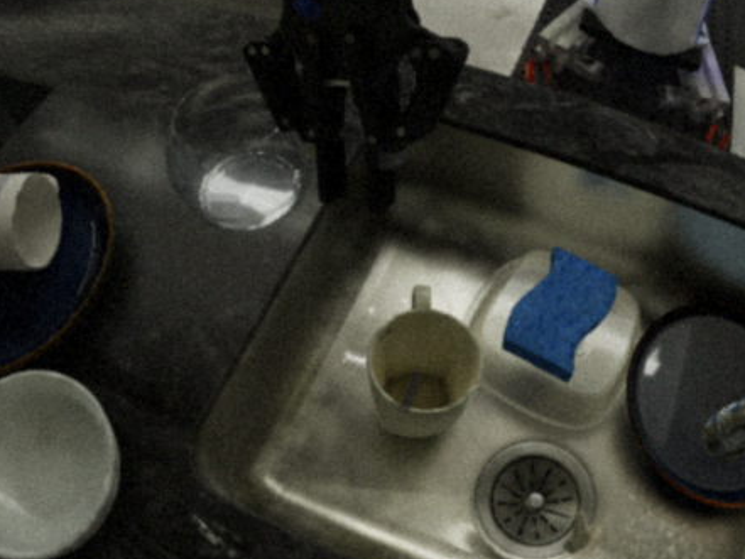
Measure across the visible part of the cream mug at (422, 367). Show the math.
True size ≈ 10.6 cm
Opposite edges: (380, 418), (461, 322)
Apparent size = sqrt((461 - 380)^2 + (418 - 322)^2) = 126 px
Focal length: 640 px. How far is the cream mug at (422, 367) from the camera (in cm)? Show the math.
Distance from the camera = focal length * true size / apparent size = 640 * 10.6 / 126 = 53.8 cm
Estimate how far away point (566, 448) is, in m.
0.567
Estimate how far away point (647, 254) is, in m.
0.620
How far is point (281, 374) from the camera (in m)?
0.585
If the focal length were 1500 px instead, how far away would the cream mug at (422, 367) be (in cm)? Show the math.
Distance from the camera = focal length * true size / apparent size = 1500 * 10.6 / 126 = 126.2 cm
